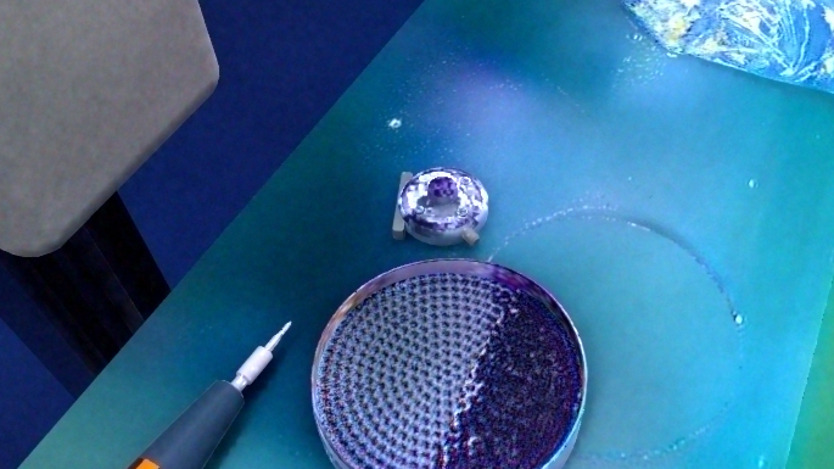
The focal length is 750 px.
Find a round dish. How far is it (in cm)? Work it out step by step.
Position in the image: (483, 346)
Endpoints: (311, 391), (586, 391)
Size in pixels = 586 - 311 = 275 px
Actual size ~ 12.9 cm
Distance = focal length * actual size / size in pixels = 750 * 12.9 / 275 = 35.2 cm
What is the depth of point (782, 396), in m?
0.360
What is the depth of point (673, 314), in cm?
39.0
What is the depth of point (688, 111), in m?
0.482
